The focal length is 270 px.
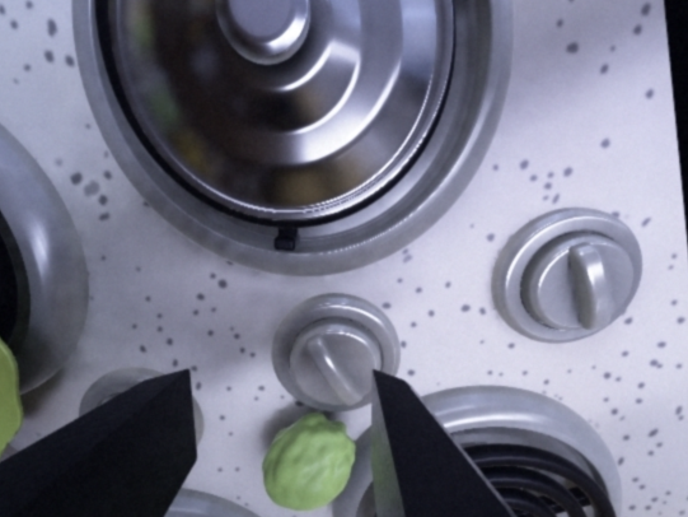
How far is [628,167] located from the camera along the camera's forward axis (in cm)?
10.0

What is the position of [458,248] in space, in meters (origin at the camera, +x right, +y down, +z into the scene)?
(0.045, -0.004, 0.107)

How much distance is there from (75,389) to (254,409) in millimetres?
82

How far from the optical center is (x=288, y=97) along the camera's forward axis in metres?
0.066

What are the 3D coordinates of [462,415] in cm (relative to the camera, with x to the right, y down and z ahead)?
(4.9, 6.6, 11.3)

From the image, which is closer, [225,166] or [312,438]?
[225,166]

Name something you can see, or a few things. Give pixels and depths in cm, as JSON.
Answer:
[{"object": "dial", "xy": [562, 285], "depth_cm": 9.8}]

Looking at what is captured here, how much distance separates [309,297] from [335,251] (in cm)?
2.7

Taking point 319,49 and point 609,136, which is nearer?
point 319,49

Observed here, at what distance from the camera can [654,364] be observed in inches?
4.64

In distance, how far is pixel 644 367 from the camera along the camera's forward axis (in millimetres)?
118

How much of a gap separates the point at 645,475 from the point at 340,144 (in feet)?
0.691

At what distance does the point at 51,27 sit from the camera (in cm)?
9.1

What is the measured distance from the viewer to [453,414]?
0.371ft

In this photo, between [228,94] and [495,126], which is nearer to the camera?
[228,94]

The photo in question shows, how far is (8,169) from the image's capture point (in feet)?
0.307

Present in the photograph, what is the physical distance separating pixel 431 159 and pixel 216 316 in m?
0.105

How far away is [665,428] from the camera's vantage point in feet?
0.412
